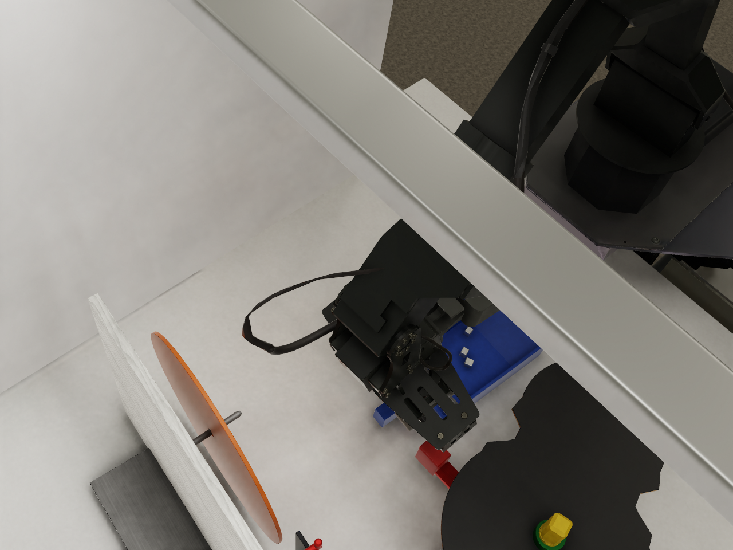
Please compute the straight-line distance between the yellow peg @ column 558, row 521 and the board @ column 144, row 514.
340 mm

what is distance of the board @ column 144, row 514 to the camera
674 mm

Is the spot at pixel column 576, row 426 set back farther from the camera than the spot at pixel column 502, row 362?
no

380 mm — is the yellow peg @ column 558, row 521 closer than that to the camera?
no

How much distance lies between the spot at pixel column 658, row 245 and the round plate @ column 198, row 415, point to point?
465 mm

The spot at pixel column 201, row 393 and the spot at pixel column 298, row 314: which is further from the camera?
the spot at pixel column 298, row 314

